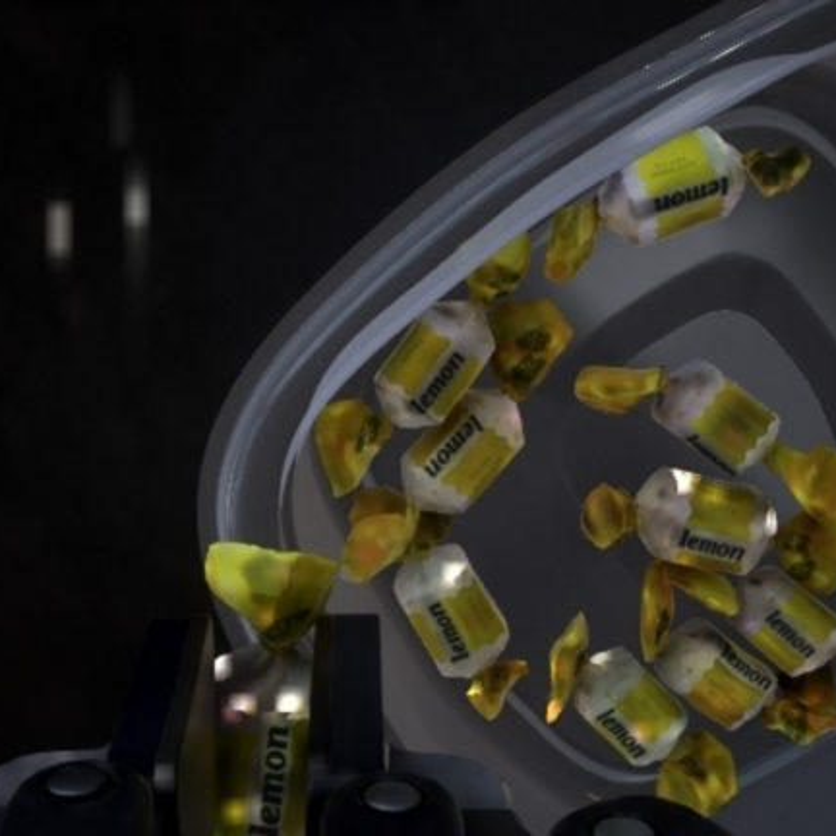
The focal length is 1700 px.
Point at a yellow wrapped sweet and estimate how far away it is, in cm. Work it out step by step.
Location: (457, 597)
Opposite edges: (420, 635), (491, 596)
Apparent span = sqrt((491 - 420)^2 + (635 - 596)^2) = 81 px
True span: about 1.5 cm
Distance = focal length * true span / apparent span = 1700 * 1.5 / 81 = 31.5 cm
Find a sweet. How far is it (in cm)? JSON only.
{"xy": [713, 173], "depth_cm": 29.8}
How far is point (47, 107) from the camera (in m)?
0.295
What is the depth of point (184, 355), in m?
0.312
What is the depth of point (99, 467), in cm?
31.6
